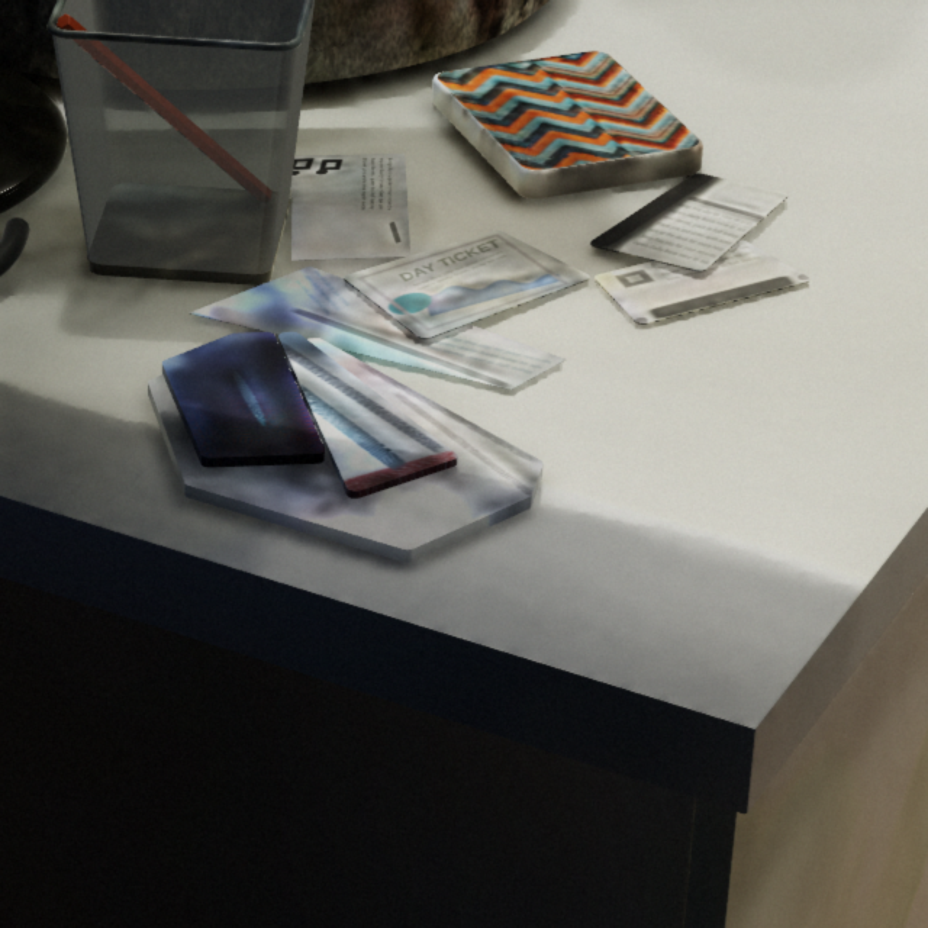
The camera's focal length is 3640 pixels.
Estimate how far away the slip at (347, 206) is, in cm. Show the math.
Actual size ≈ 4.7 cm
Edges: (291, 208), (407, 205)
Size in pixels = √((407 − 291)² + (208 − 205)²) = 116 px
Distance from the camera = focal length × actual size / size in pixels = 3640 × 4.7 / 116 = 147.5 cm
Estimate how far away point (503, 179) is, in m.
1.491
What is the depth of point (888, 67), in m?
1.601
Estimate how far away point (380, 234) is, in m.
1.439
